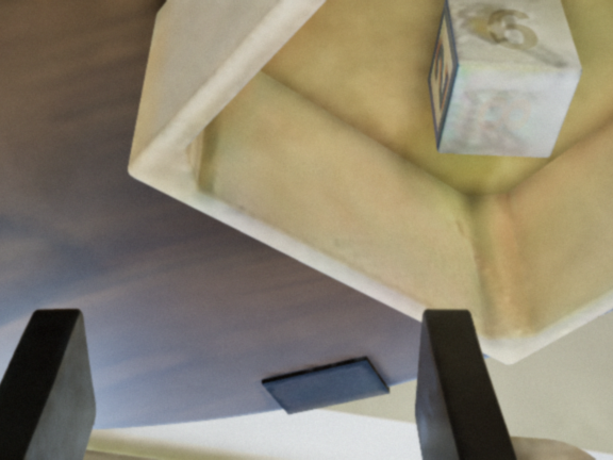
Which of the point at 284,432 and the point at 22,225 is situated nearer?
the point at 22,225

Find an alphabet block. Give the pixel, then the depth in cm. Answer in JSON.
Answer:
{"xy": [485, 107], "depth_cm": 22.3}

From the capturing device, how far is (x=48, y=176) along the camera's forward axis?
0.296m

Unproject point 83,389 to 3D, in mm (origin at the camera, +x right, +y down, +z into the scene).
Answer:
(-34, 24, 136)

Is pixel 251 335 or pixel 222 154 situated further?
pixel 251 335

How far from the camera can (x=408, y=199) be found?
0.878 feet

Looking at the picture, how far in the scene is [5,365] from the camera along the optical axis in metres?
0.383

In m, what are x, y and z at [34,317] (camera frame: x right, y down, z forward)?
(-0.040, 0.013, 0.132)

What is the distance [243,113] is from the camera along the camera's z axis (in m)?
0.237

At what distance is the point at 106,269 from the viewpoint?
0.333 metres

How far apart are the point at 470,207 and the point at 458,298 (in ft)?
0.143

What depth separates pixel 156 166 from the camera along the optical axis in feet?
0.670

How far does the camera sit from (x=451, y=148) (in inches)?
9.19

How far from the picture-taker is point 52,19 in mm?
249

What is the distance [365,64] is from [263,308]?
0.130 metres

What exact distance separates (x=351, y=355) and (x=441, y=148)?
0.160 meters

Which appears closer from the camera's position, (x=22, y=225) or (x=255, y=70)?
(x=255, y=70)

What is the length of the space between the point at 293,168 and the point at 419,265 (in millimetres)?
46
